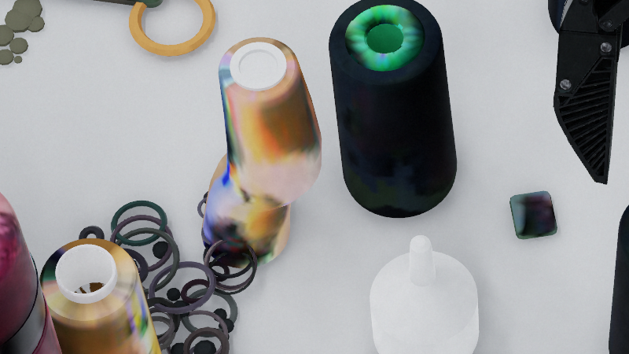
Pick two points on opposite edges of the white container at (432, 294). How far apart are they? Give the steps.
Actual span ≈ 4.9 cm
Edges: (370, 294), (477, 294)
Apparent span = 477 - 370 = 107 px
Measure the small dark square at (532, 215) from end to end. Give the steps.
Actual span ≈ 2.0 cm
Edges: (512, 219), (554, 211)
Apparent span = √((554 - 512)² + (219 - 211)²) = 43 px
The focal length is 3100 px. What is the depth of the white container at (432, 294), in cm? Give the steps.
Depth = focal length · actual span / apparent span = 3100 · 4.9 / 107 = 142.0 cm
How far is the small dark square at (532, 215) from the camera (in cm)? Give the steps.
Depth = focal length · actual span / apparent span = 3100 · 2.0 / 43 = 144.2 cm
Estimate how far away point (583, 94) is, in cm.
128.5
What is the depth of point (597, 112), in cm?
128.8
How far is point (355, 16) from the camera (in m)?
1.414
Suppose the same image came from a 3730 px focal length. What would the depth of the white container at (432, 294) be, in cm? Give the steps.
Depth = focal length · actual span / apparent span = 3730 · 4.9 / 107 = 170.8 cm
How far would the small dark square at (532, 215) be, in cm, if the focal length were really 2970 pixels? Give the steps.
Depth = focal length · actual span / apparent span = 2970 · 2.0 / 43 = 138.1 cm
